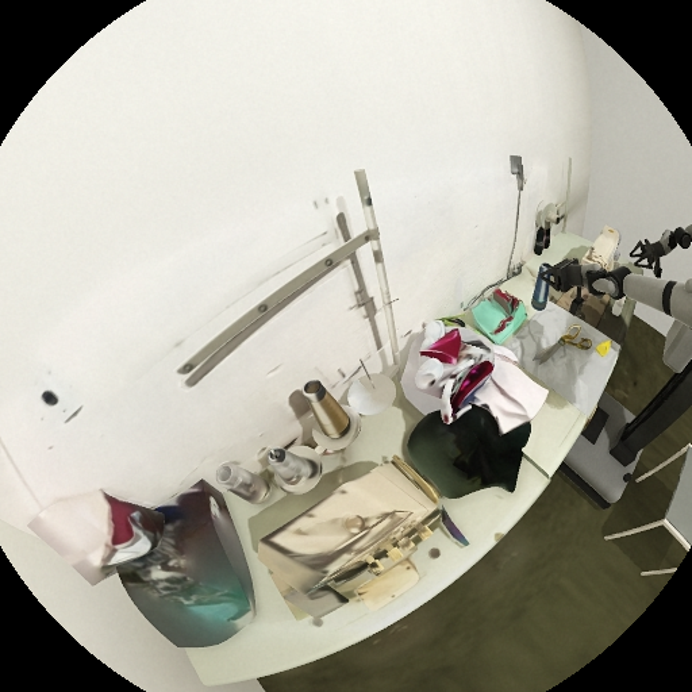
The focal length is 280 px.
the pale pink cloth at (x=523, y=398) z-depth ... 556 millimeters
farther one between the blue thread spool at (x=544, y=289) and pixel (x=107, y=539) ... the blue thread spool at (x=544, y=289)
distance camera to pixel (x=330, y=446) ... 612 millimeters
